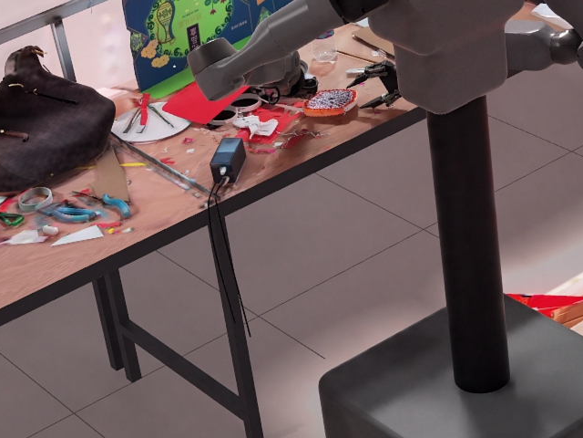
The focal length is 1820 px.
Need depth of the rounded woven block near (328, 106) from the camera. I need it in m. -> 4.27 meters
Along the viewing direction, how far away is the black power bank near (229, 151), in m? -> 4.09 meters
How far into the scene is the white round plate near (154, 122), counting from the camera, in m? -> 4.38 meters
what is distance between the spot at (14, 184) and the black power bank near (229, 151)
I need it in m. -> 0.50 meters
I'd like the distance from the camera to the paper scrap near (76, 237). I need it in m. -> 3.95 meters
